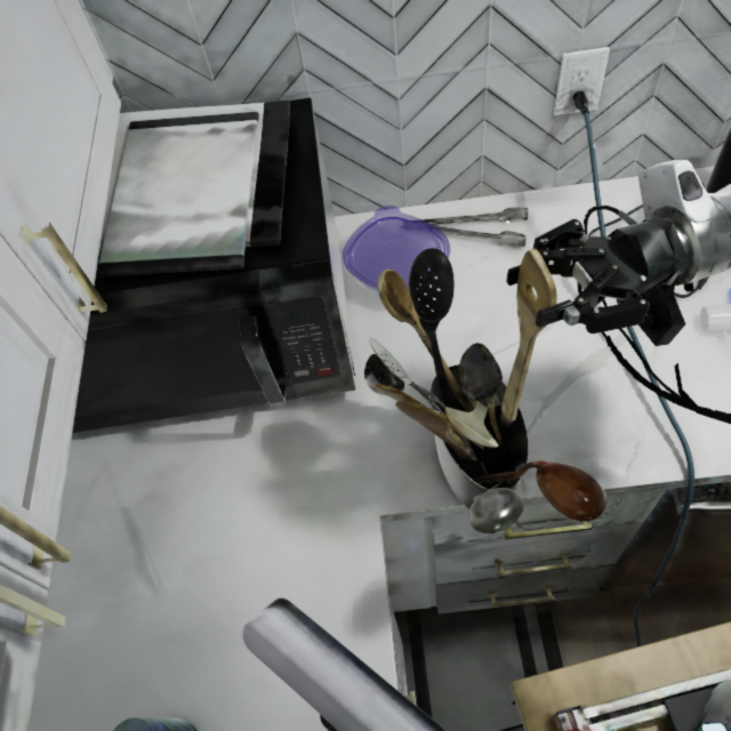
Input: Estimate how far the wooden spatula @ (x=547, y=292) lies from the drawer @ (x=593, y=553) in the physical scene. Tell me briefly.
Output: Roughly 35.6 inches in a straight line.
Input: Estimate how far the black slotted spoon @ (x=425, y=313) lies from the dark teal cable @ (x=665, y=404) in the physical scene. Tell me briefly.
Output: Roughly 17.2 inches in a straight line.
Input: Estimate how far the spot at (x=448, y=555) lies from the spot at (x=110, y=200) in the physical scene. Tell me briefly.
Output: Roughly 34.3 inches in a straight line.
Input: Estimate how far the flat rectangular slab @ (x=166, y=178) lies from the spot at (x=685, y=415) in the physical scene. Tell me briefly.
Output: Roughly 34.5 inches in a straight line.
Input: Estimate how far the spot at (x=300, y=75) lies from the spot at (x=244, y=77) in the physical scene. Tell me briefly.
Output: Roughly 3.6 inches in a straight line.
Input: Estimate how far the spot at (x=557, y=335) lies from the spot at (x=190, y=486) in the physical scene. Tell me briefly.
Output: Roughly 26.4 inches in a straight line.
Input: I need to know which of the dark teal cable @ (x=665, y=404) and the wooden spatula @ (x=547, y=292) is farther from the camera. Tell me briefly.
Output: The dark teal cable, I'd say.
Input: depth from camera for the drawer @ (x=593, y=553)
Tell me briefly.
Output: Maybe 56.4 inches.
